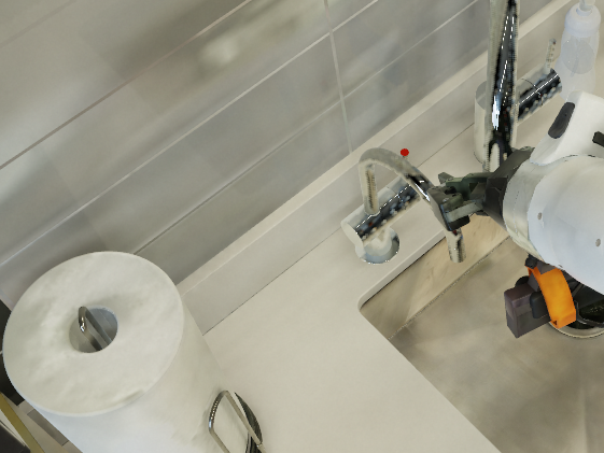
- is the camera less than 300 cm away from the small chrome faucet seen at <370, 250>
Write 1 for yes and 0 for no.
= 1
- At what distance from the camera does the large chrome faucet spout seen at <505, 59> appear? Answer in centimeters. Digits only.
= 84.3
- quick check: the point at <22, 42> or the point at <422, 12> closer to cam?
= point at <22, 42>
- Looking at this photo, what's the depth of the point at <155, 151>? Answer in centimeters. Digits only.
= 90.9
